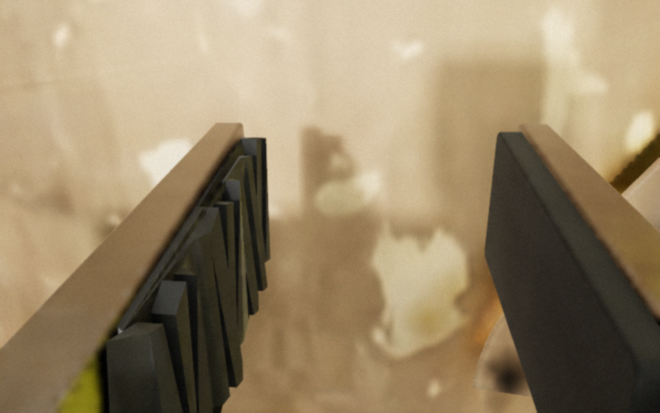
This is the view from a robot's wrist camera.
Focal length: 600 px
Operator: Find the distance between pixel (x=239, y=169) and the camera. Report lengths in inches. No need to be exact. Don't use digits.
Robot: Three inches.
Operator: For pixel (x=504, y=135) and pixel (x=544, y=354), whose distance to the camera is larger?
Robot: Pixel (x=504, y=135).
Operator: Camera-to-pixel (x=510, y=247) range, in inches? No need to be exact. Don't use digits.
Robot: Three inches.
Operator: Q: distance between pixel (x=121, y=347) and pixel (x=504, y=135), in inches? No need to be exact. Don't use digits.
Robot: Two inches.
